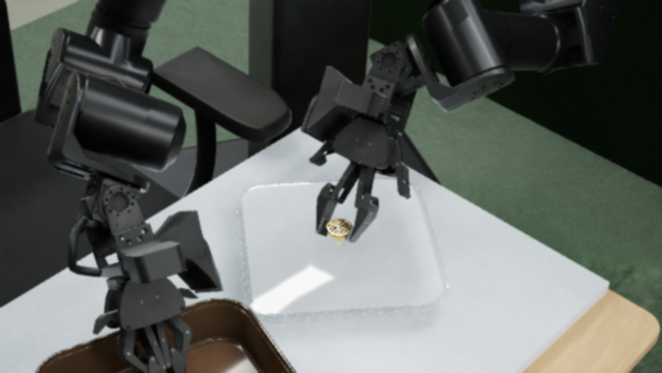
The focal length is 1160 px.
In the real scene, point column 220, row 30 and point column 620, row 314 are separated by 1.80 m, point to point.
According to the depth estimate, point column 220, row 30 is 3.06 m from the camera.
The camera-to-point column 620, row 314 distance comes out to 1.49 m.
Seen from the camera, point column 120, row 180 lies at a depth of 1.21 m.
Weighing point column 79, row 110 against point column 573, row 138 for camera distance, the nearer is point column 79, row 110.
